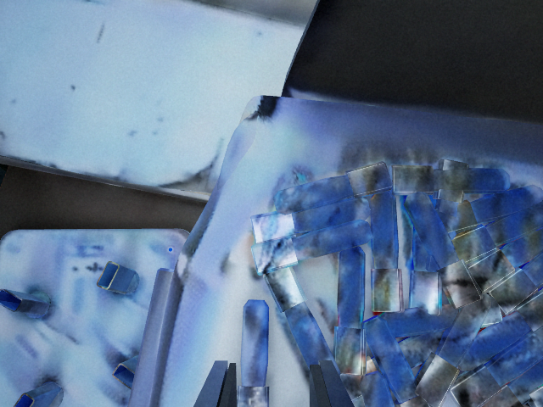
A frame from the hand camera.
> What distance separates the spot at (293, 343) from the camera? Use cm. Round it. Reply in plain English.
Somewhere near 18 centimeters.
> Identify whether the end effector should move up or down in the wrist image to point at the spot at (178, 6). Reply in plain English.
It has to go up to point at the spot at (178, 6).
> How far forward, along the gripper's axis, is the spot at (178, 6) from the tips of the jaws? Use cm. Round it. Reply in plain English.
Still 24 centimeters.
